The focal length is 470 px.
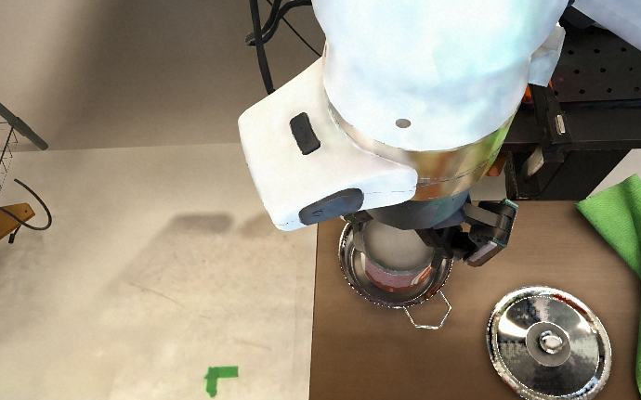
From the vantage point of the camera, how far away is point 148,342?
45.34 inches

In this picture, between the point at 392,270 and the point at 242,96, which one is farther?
the point at 242,96

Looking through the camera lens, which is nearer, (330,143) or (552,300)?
(330,143)

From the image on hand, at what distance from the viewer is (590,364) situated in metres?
0.38

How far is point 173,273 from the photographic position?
1226mm

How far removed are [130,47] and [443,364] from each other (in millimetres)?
1592

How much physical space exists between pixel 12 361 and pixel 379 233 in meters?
1.18

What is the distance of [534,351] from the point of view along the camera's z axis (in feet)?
1.27

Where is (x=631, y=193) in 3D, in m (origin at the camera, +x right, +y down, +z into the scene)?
(0.279, -0.006, 0.416)

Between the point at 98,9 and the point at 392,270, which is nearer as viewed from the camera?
the point at 392,270

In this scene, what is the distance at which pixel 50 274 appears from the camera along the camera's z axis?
49.81 inches

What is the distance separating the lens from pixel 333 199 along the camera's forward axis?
20.7 cm

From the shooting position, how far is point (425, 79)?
14.5cm

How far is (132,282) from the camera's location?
4.027 ft

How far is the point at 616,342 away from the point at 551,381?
6.6 cm

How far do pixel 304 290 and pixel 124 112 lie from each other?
0.84 m

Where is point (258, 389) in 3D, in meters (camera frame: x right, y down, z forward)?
(-0.141, 0.432, 1.075)

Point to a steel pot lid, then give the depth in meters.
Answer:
(531, 329), 0.395 meters
